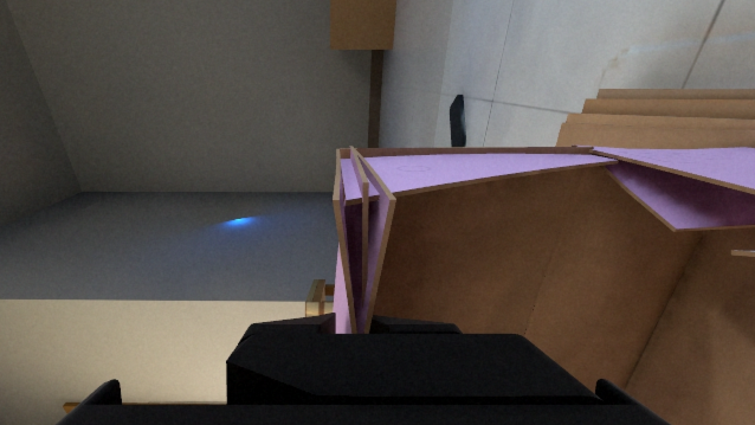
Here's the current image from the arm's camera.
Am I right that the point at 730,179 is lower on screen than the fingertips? No.
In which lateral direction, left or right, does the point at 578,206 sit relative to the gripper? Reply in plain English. right
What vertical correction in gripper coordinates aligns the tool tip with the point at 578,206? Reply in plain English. The gripper's vertical error to the point at 578,206, expressed in its own frame, is 5.6 cm up.
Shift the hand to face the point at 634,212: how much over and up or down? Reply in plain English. I'd say 18.9 cm to the right and 5.2 cm up.
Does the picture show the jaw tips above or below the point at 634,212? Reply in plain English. In the picture, the jaw tips are below the point at 634,212.
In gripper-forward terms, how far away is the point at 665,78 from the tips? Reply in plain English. Around 18.9 cm to go.
